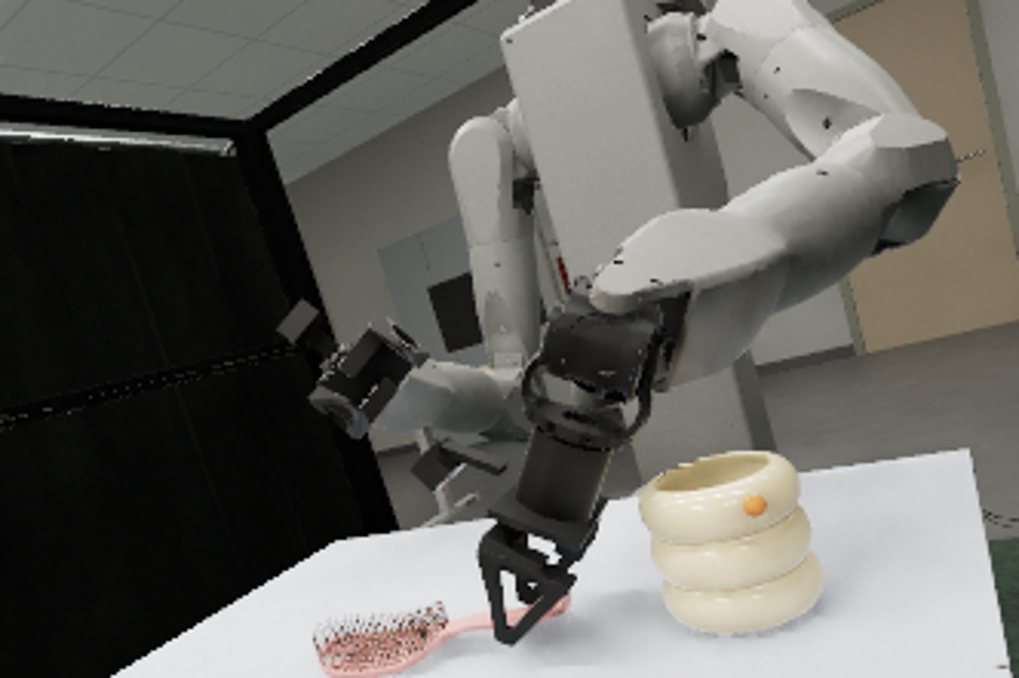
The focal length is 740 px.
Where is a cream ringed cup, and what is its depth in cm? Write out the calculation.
Location: (710, 556)
Edge pixels: (653, 563), (810, 524)
Span in the image = √((810 - 653)² + (563 - 524)²) = 162 px
Actual span ≈ 10.1 cm
Depth = focal length · actual span / span in the image = 740 · 10.1 / 162 = 46.1 cm
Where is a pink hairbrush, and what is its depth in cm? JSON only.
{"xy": [372, 661], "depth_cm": 58.1}
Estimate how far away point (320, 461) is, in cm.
219.6
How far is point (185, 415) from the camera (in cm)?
185.3
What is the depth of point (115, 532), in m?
1.652
